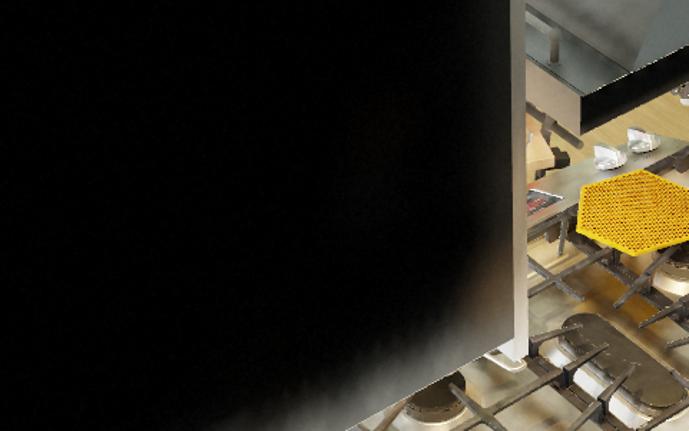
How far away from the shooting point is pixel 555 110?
1.886 metres

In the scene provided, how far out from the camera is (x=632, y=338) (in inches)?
110.42

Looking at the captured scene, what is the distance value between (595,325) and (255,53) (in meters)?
1.296

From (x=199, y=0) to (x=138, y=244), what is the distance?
215mm

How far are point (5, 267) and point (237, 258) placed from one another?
223mm

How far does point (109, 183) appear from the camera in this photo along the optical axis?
157.1 centimetres

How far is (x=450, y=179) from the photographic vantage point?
180.7 centimetres

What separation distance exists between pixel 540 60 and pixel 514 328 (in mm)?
275

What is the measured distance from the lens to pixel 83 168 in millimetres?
1547

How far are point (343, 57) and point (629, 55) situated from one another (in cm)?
34.5

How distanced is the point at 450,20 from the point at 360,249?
0.226 meters

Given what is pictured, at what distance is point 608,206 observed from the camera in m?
2.908

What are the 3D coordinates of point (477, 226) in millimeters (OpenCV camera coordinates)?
(125, 11, 1863)

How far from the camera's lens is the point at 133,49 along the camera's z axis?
1.518 metres

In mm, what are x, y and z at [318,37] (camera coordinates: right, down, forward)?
(-21, -144, 1624)

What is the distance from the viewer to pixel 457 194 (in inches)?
71.76

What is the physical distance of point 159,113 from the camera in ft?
5.134

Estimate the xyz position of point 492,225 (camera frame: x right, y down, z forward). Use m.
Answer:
(0.139, 0.009, 1.875)
